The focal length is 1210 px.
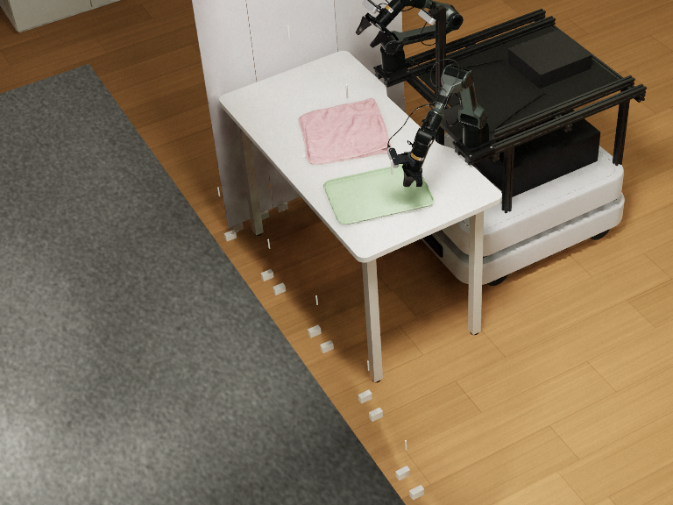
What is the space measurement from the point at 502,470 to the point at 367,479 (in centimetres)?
50.1

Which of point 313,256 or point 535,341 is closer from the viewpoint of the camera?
point 535,341

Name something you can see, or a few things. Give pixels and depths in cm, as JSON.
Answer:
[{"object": "pink towel", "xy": [355, 137], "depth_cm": 475.8}]

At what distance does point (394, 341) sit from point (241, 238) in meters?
0.95

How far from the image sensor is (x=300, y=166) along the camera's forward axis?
4670mm

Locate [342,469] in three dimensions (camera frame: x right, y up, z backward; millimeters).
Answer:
(21, -812, -4521)

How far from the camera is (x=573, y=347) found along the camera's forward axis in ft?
16.07

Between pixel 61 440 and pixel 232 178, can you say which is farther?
pixel 232 178

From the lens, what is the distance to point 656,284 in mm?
5127

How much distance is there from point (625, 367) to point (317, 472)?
1303 millimetres

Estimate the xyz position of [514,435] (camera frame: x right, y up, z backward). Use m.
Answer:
(0.678, -0.695, -4.592)

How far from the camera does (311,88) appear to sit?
5044 mm

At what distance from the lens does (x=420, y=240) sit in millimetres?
5422

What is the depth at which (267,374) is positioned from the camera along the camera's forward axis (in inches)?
192.48

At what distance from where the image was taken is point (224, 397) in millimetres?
4815

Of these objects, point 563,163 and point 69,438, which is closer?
point 69,438

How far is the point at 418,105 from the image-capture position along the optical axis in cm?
616.4

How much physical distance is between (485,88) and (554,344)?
1.08 meters
